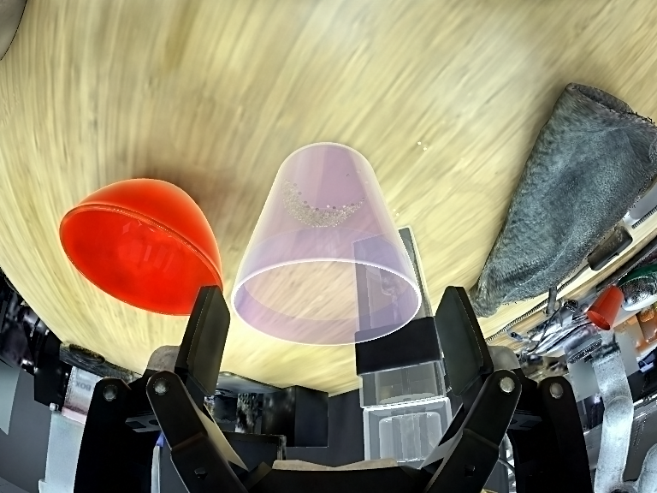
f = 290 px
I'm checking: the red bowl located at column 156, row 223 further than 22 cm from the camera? no
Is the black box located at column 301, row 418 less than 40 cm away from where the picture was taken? no
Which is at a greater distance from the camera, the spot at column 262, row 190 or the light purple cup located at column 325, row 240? the spot at column 262, row 190
